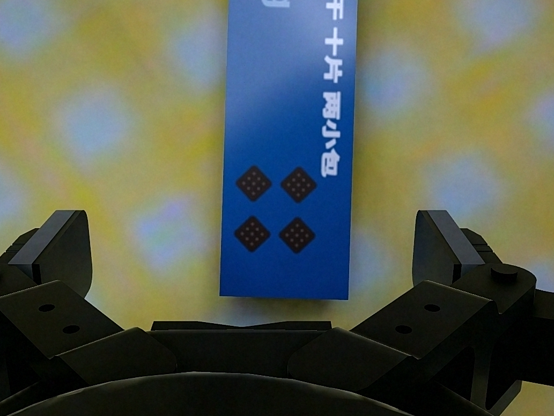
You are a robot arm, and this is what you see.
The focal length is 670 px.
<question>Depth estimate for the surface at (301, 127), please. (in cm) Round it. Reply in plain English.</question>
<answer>Its depth is about 24 centimeters.</answer>
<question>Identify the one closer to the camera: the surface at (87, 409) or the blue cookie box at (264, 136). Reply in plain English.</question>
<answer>Pretty sure it's the surface at (87, 409).</answer>
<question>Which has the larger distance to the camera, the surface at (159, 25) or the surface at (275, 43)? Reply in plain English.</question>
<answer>the surface at (159, 25)</answer>
